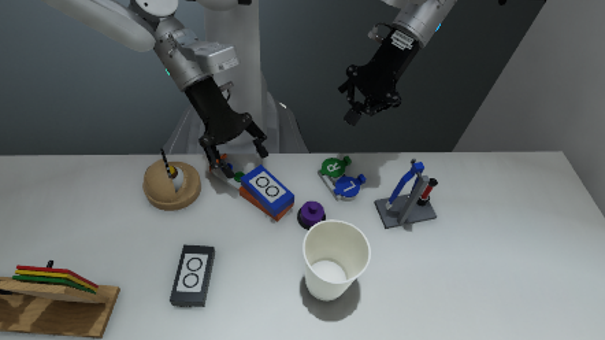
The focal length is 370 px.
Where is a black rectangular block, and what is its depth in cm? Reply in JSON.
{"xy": [196, 258], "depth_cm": 53.1}
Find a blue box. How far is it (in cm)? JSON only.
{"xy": [277, 191], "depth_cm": 59.3}
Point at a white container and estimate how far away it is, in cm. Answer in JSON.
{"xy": [325, 276], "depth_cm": 55.8}
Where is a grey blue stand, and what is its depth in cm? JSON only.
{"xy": [400, 207], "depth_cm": 64.7}
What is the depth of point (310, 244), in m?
0.506
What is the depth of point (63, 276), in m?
0.401
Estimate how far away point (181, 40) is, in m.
0.502
